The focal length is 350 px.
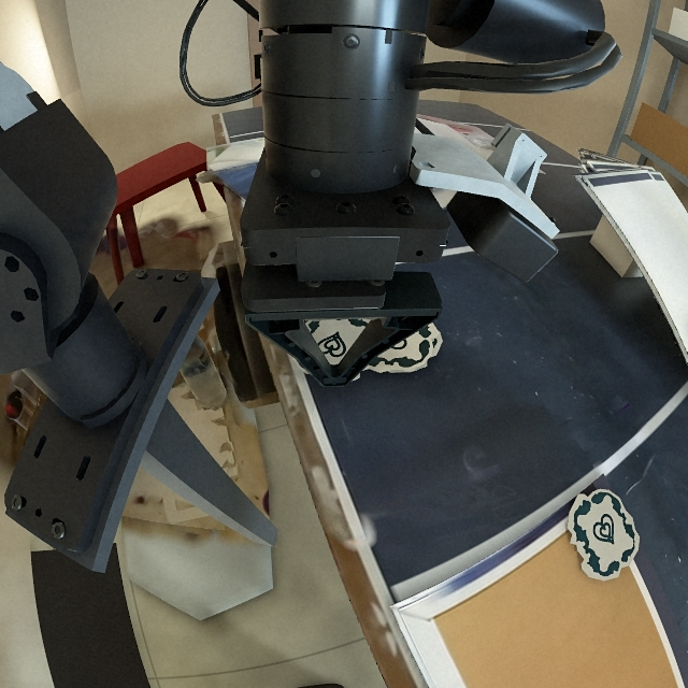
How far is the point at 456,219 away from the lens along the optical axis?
14.3cm

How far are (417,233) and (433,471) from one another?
0.431 feet

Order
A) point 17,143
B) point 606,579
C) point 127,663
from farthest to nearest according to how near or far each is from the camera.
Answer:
point 127,663 → point 606,579 → point 17,143

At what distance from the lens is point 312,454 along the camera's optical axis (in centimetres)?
18.3

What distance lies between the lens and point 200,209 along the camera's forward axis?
1.55 meters

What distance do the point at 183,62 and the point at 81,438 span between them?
18.8 centimetres

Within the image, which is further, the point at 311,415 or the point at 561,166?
the point at 561,166

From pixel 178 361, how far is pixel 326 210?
0.15 meters

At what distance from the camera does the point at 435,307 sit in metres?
0.12

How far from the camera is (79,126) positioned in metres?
0.10

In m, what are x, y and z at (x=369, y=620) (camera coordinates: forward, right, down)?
(0.128, 0.012, 0.130)

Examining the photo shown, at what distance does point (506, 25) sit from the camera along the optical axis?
73mm

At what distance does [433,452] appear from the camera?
0.18 meters

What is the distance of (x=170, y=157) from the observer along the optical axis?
3.612ft

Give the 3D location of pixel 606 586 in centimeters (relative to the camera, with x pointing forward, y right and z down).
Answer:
(12.3, 14.9, 13.7)

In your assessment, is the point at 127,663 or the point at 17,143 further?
the point at 127,663

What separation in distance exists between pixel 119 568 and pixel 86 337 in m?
0.85

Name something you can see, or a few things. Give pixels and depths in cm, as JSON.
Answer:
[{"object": "white rectangular panel", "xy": [636, 194], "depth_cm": 24.0}]
